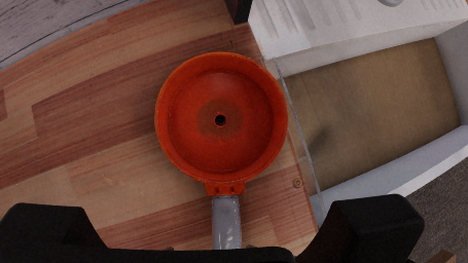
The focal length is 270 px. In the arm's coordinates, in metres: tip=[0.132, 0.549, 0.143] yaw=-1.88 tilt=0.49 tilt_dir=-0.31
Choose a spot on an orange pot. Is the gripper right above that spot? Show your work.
Orange pot: pixel (221, 112)
Where the gripper would land: (209, 226)
Offset right in the picture ~ 0.012 m
Offset up in the picture ~ 0.089 m
Picture right, in the arm's axes = (cos(yaw), sin(yaw)) = (cos(-1.88), sin(-1.88)) = (-0.304, -0.953)
Picture up, in the arm's axes = (-sin(yaw), cos(yaw)) = (0.953, -0.304)
Move = offset right * picture right + offset up * picture up = 0.012 * (-0.304, -0.953) + 0.089 * (0.953, -0.304) = (0.081, -0.038) m
New position = tip + move = (0.132, 0.549) + (0.081, -0.038) = (0.213, 0.511) m
Length of the move = sqrt(0.081**2 + (-0.038)**2) = 0.089 m
Lined up (within 0.02 m)? 0.089 >= 0.02, so no
